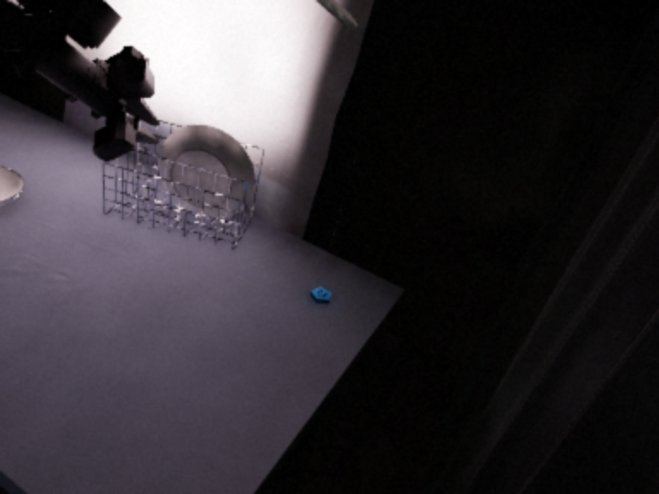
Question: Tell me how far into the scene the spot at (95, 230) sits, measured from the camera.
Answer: 76.1 centimetres

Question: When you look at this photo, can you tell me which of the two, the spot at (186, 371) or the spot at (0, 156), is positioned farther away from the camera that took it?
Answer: the spot at (0, 156)

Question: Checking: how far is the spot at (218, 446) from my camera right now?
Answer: 47.8 centimetres

